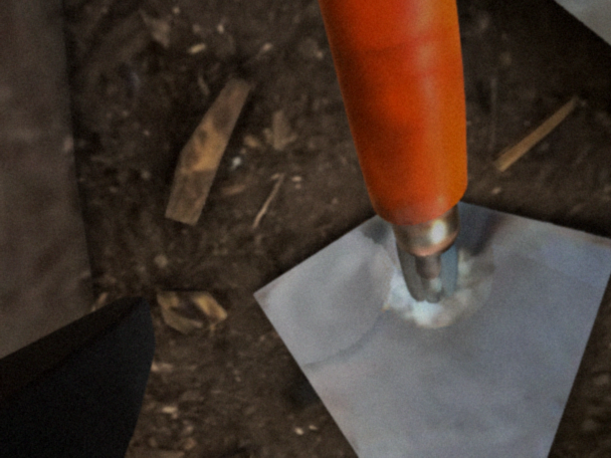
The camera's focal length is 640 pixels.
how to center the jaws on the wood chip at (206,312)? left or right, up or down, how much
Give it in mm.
left by 61 mm, down by 66 mm

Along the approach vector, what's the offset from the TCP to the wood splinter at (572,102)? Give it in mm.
109 mm

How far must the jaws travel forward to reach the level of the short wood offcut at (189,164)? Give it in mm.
106 mm

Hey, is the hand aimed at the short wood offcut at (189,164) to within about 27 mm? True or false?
false

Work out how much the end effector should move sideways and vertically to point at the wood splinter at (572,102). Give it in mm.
right by 62 mm, up by 15 mm

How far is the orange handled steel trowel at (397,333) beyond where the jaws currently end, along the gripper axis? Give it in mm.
112 mm

